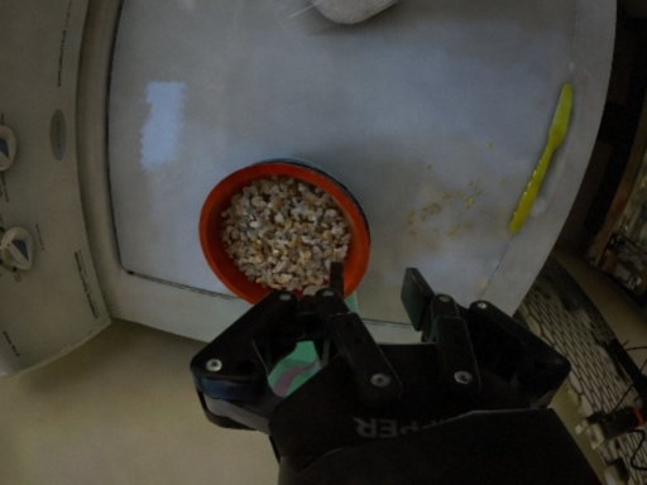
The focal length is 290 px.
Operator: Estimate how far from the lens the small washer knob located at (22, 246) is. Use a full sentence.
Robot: The z-distance from the camera to the small washer knob located at (22, 246) is 6.2 inches.
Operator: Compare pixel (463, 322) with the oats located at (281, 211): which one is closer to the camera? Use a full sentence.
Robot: In the depth comparison of pixel (463, 322) and the oats located at (281, 211), the closer one is pixel (463, 322).
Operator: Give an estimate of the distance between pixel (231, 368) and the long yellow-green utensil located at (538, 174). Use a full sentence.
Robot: The vector from pixel (231, 368) to the long yellow-green utensil located at (538, 174) has a length of 12.0 inches.
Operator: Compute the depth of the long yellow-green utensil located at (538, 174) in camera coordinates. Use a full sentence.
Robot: The estimated depth of the long yellow-green utensil located at (538, 174) from the camera is 8.9 inches.
